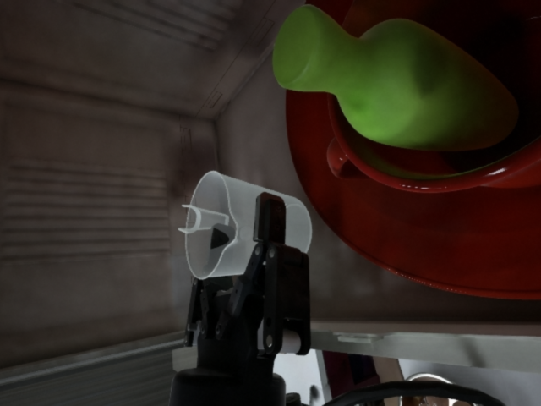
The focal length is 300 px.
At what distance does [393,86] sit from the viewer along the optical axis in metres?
0.093

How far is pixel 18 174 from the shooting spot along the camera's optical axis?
28.8 centimetres

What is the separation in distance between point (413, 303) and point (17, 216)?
0.343m

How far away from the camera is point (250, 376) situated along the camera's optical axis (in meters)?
0.172

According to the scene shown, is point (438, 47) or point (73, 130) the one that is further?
point (73, 130)

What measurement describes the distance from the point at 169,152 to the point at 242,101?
0.114 metres

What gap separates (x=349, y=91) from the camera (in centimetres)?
9.5

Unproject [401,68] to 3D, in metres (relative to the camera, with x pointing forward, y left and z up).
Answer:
(0.091, -0.039, 0.040)

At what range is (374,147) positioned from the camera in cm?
12.8

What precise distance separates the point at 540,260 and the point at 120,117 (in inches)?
15.64

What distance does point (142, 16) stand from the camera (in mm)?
269

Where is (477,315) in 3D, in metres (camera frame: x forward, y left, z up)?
(0.158, -0.107, -0.058)

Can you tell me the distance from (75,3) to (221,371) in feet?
1.015

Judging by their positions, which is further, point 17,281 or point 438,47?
point 17,281

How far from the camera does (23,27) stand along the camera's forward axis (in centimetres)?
26.0

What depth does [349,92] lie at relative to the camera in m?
0.095

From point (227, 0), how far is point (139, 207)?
0.232 metres

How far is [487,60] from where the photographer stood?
15.5 cm

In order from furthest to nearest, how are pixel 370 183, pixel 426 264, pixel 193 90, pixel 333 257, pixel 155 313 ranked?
pixel 193 90, pixel 155 313, pixel 333 257, pixel 370 183, pixel 426 264

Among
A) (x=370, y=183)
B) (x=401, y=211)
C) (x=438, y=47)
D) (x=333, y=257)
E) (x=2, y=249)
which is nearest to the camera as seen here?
(x=438, y=47)

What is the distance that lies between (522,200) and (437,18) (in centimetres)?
9.1

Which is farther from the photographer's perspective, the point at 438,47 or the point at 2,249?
the point at 2,249

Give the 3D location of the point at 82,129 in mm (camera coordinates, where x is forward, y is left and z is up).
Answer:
(336, 214, 83)
